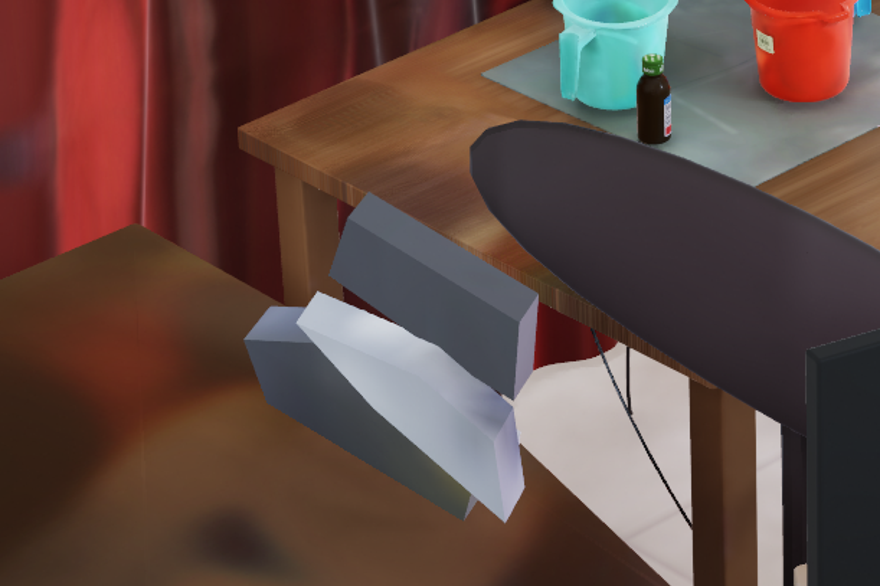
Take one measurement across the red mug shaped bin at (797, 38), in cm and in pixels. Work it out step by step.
True size ≈ 10.5 cm
Edges: (753, 31), (852, 31)
Size in the image = 852 − 753 = 99 px
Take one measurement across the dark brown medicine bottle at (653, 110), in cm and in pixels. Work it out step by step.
True size ≈ 7.6 cm
Edges: (653, 76), (653, 145)
Size in the image = 145 − 76 = 69 px
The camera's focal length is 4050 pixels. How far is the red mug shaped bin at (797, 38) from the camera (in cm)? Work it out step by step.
Depth = focal length × true size ÷ size in the image = 4050 × 10.5 ÷ 99 = 429.5 cm
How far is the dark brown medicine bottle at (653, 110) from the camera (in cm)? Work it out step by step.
Depth = focal length × true size ÷ size in the image = 4050 × 7.6 ÷ 69 = 446.1 cm
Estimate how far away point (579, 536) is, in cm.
365.2
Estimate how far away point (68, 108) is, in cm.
451.3
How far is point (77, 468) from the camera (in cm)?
376.6
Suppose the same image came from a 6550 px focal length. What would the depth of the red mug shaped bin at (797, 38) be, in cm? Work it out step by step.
Depth = focal length × true size ÷ size in the image = 6550 × 10.5 ÷ 99 = 694.7 cm
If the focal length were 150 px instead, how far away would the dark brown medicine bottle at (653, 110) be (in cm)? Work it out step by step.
Depth = focal length × true size ÷ size in the image = 150 × 7.6 ÷ 69 = 16.5 cm
